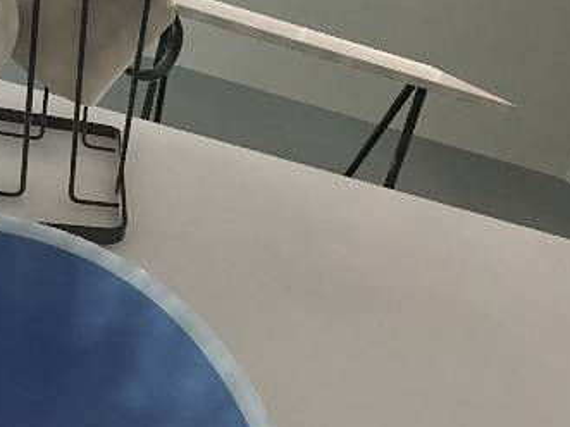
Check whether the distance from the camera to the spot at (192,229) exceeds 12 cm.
yes
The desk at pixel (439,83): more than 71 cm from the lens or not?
yes
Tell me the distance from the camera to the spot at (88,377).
5.6 cm
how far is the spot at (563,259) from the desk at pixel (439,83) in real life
102.6 cm
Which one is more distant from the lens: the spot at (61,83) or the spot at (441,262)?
the spot at (441,262)
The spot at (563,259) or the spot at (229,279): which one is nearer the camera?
the spot at (229,279)
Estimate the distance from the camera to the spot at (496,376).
23.2 cm
